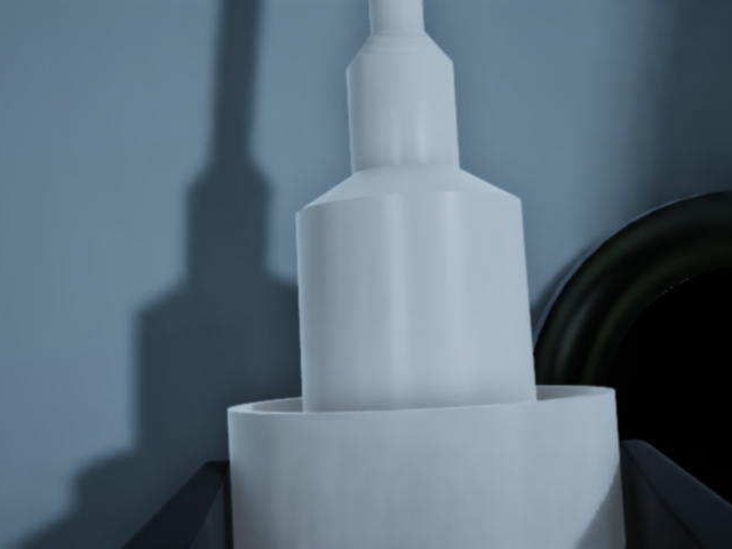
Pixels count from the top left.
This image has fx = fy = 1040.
**Question:** Tell me the distance from the camera to the spot at pixel (245, 21). Report lengths in millimetres. Digits only.
**Answer:** 146

**Question:** What's the spatial distance between the spot at pixel (245, 21) and the spot at pixel (30, 487)? Report lengths in millimetres. Digits only.
**Answer:** 70

**Question:** In this picture, how far from the camera is the spot at pixel (501, 141)? Report lengths in millimetres. Digits only.
**Answer:** 156

**Question:** Tell me how far into the scene the spot at pixel (185, 212) sits, measured from the camera. Report lengths in millimetres. Digits only.
**Answer:** 147

**Question:** Estimate the true distance between the spot at pixel (152, 355) and the spot at pixel (284, 197). Report lengths in millimetres. Digits only.
**Answer:** 29

**Question:** Is the spot at pixel (284, 197) out past 200mm from the camera? (Y/N)
**Answer:** N

**Question:** In the actual world, the spot at pixel (253, 46) is how far from the spot at pixel (185, 212)? Report lengths in millimetres. Digits only.
**Answer:** 25

**Question:** what depth is the spot at pixel (30, 487) at
Report lengths in millimetres. Digits only.
**Answer:** 137

